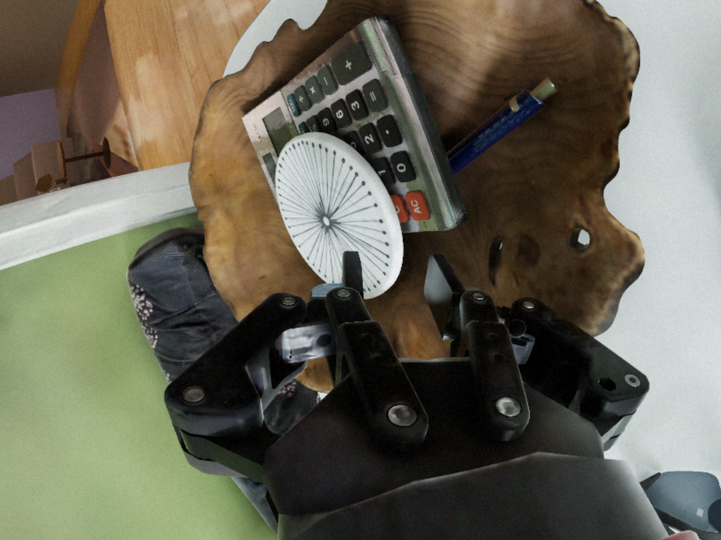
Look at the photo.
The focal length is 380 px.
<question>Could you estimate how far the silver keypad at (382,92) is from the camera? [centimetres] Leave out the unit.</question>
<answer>15.3</answer>
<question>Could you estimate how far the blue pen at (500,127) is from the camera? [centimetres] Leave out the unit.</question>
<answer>14.7</answer>
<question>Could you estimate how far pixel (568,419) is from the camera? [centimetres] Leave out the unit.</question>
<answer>8.3</answer>
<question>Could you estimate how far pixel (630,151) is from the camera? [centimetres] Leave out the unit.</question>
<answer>14.1</answer>
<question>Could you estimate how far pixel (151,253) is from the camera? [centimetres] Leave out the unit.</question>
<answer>59.4</answer>
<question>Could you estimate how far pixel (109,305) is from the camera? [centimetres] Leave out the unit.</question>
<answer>68.5</answer>
